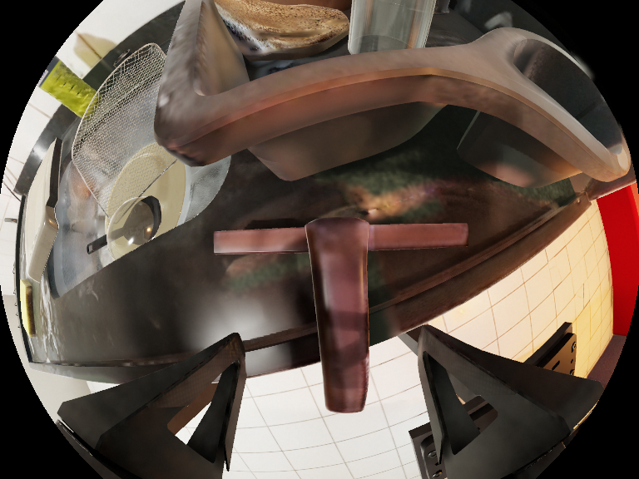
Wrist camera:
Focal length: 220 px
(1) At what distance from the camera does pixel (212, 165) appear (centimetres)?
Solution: It's 29.4 cm away.
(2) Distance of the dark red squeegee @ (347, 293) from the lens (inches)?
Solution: The dark red squeegee @ (347, 293) sits about 4.0 in away.
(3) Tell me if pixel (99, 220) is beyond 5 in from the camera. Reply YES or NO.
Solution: YES
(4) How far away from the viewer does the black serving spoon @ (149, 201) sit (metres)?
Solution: Its depth is about 0.238 m.
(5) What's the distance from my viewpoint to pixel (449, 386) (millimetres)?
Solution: Its depth is about 67 mm.
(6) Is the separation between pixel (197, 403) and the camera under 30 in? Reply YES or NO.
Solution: YES
